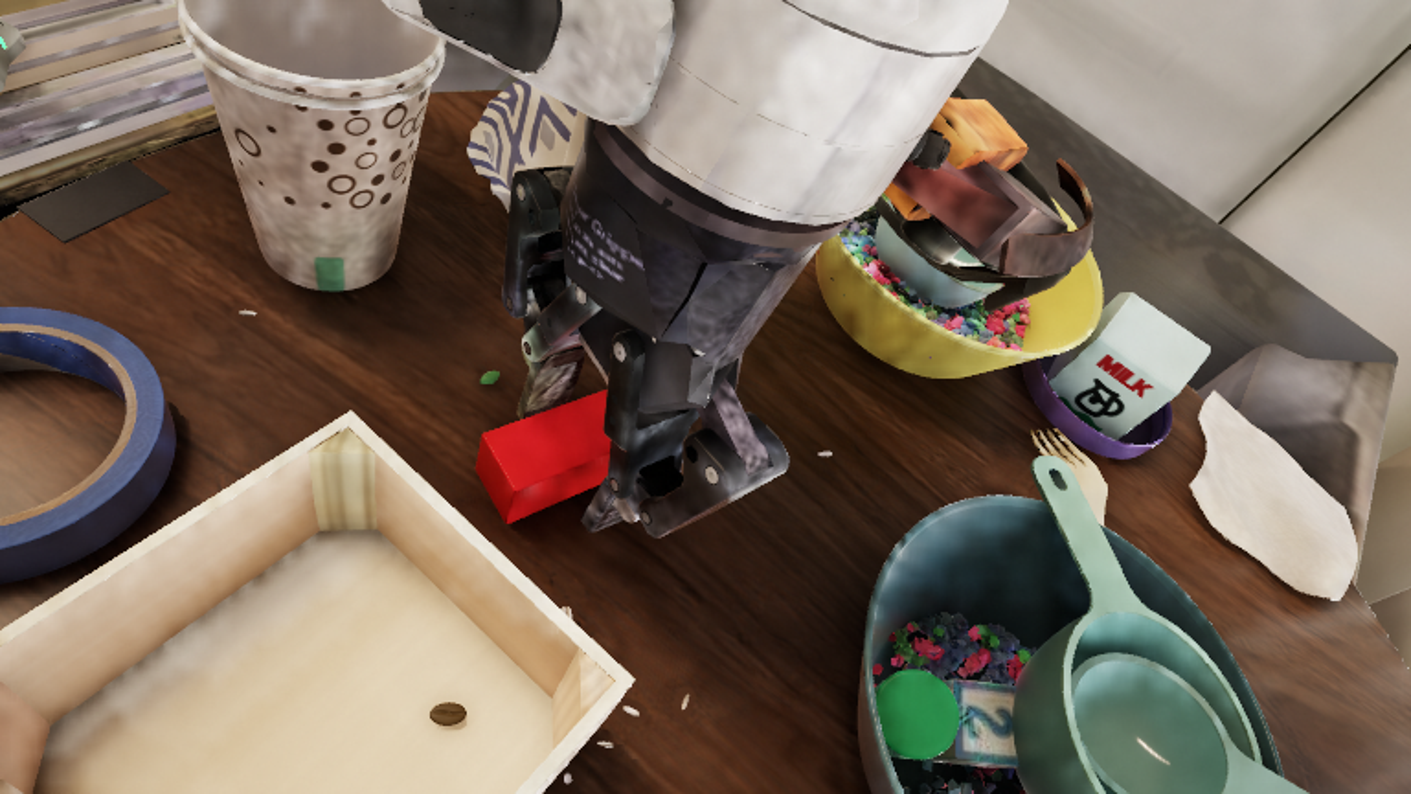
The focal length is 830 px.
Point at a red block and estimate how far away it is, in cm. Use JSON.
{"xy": [533, 447], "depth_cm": 33.1}
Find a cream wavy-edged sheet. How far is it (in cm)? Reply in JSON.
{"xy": [1320, 535], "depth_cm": 49.2}
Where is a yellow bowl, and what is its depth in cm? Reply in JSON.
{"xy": [886, 322], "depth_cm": 41.8}
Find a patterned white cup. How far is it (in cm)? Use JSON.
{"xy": [307, 155], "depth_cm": 30.4}
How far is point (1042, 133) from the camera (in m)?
1.348
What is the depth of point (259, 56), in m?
0.337
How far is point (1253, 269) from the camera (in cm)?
129.8
